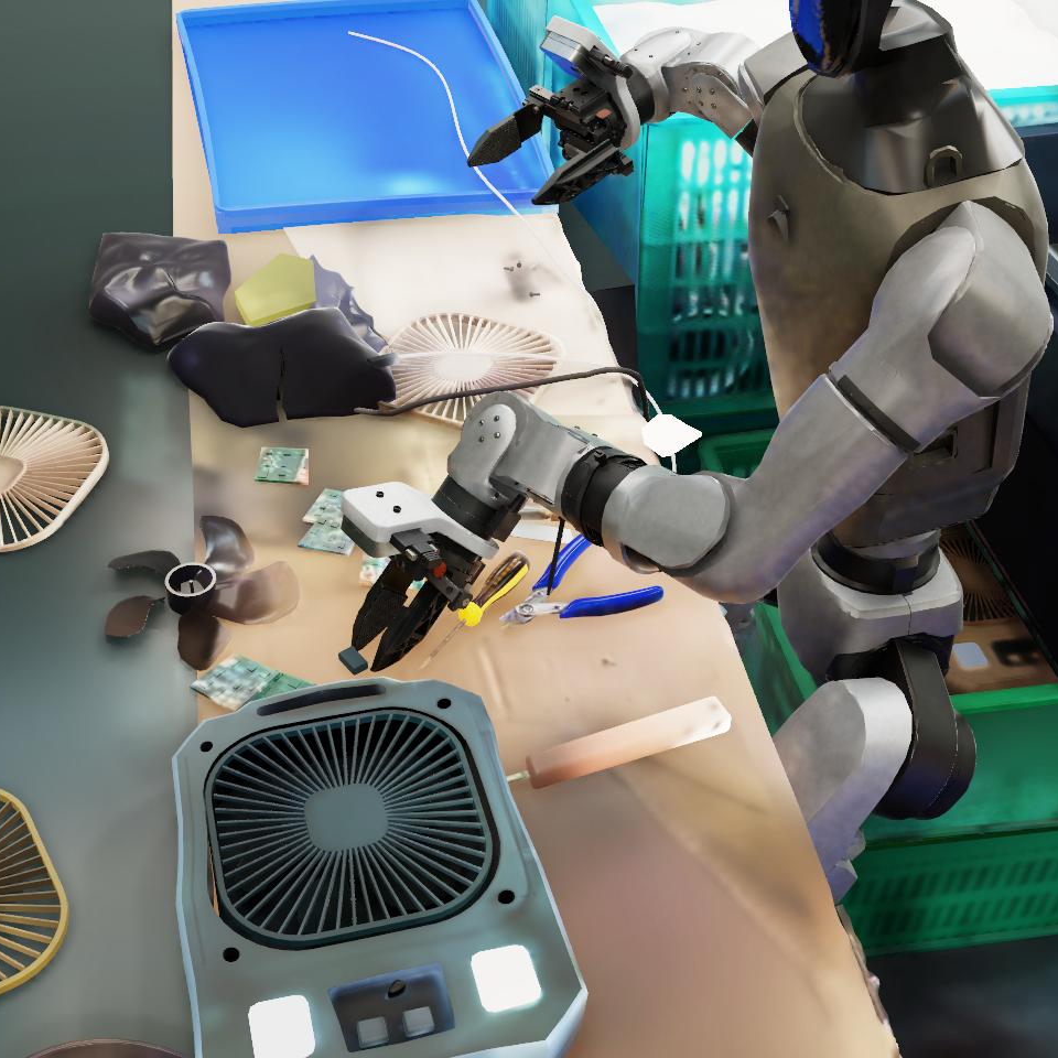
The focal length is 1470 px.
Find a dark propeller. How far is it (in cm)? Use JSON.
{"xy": [225, 549], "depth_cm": 108.3}
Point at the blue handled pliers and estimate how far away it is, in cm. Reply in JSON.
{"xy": [590, 607], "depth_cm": 104.3}
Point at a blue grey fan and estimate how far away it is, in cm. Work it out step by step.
Position in the image: (422, 902)
Endpoints: (177, 876), (542, 865)
Apparent span = sqrt((542 - 177)**2 + (876 - 865)**2) = 365 px
True span ~ 20.3 cm
Depth = focal length * true span / apparent span = 1470 * 20.3 / 365 = 81.8 cm
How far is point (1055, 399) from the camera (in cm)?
140.8
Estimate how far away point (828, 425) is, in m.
0.788
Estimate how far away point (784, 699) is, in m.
1.511
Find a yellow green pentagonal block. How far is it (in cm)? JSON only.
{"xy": [266, 288], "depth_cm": 135.2}
